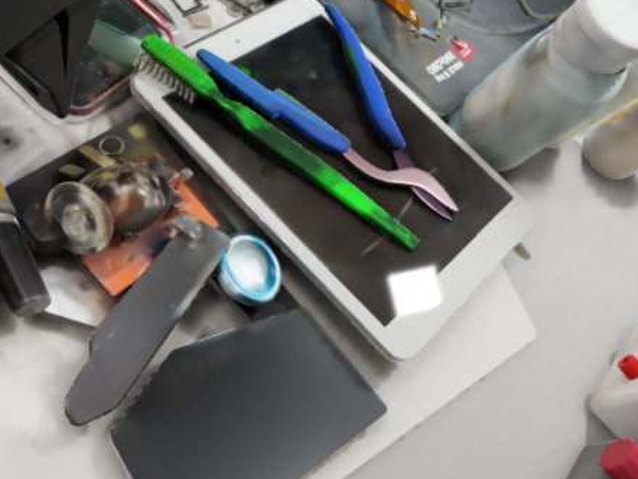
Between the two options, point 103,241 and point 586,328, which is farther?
point 586,328

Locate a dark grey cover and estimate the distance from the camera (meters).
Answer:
(251, 381), 0.265 meters

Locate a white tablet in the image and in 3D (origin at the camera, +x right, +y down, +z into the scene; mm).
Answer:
[347,261], at (14, 11, 290)

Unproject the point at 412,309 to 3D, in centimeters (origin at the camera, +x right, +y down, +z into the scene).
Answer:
(4.5, 3.5, 28.9)

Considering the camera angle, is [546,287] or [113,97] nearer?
[113,97]

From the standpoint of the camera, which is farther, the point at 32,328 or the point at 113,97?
the point at 113,97

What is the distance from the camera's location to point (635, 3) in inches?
12.09

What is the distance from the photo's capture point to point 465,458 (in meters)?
0.30

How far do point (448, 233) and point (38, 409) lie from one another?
0.21m

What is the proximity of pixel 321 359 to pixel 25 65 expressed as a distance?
0.17m

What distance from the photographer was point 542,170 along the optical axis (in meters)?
0.41

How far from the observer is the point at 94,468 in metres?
0.24

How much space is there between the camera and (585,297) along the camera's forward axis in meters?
0.38

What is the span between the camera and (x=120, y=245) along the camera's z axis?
0.880ft

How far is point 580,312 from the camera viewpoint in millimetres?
370

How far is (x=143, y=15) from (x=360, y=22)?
0.428 feet

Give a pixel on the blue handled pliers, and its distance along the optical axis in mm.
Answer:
(282, 100), 319 mm

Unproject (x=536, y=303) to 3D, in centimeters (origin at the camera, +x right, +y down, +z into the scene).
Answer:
(13.1, 3.9, 36.0)

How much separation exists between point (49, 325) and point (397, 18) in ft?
0.92

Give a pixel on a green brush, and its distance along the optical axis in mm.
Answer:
[240,116], 303 mm

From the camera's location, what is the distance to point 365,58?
35.0cm
